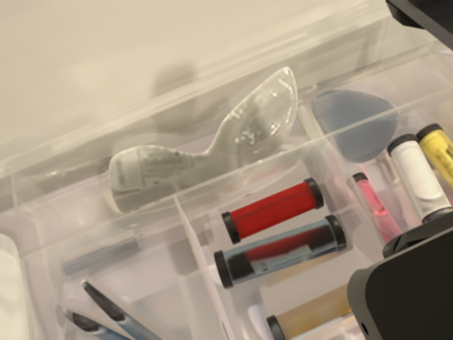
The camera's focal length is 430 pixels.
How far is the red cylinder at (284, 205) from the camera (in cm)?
23.6
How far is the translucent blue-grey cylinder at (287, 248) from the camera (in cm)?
21.8
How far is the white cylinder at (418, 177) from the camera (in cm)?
22.9
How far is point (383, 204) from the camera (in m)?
0.24
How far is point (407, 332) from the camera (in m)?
0.07
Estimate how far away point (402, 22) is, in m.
0.10
